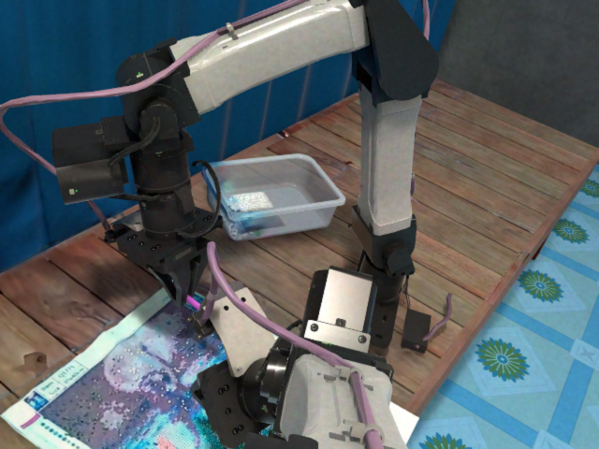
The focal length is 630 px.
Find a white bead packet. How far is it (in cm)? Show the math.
Location: (246, 202)
Endpoints: (231, 204), (268, 199)
Size in pixels = √((268 - 231)² + (204 - 199)²) = 37 px
True size ≈ 6.5 cm
Distance from the camera = focal length · true size / size in pixels = 630 · 6.5 / 37 = 110.7 cm
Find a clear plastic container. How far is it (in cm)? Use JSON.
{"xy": [290, 181], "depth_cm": 113.7}
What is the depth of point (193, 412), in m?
0.732
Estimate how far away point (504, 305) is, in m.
1.496
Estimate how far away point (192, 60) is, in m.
0.567
